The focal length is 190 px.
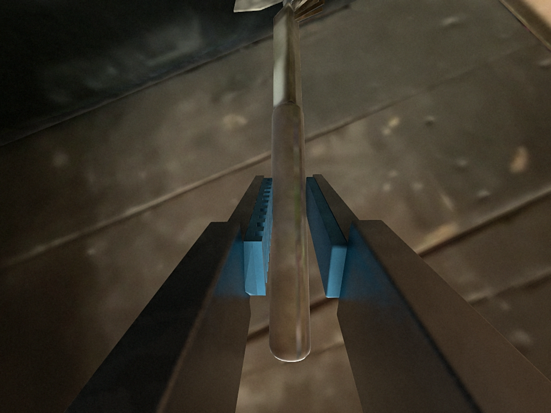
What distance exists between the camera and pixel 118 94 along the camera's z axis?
161mm

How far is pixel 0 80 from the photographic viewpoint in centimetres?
12.0

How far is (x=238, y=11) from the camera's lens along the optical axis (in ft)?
0.397

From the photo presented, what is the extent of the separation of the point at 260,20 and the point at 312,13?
6.8cm

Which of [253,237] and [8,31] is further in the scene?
[8,31]

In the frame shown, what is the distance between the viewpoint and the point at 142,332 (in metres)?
0.018

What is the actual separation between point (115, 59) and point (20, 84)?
0.194 feet

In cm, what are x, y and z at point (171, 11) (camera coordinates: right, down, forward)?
(-6.6, -12.4, 12.3)

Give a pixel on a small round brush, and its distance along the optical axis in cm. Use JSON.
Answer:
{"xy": [283, 294], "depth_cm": 7.2}

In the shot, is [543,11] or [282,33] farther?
[543,11]

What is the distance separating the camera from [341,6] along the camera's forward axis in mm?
178

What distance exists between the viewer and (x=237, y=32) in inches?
5.83

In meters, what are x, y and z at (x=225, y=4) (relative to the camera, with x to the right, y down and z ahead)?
(-0.034, -0.135, 0.129)

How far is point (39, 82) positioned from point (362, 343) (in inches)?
8.77

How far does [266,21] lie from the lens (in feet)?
0.491

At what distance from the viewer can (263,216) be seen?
0.052m

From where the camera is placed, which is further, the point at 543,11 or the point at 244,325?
the point at 543,11

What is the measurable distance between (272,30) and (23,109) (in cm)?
19.6
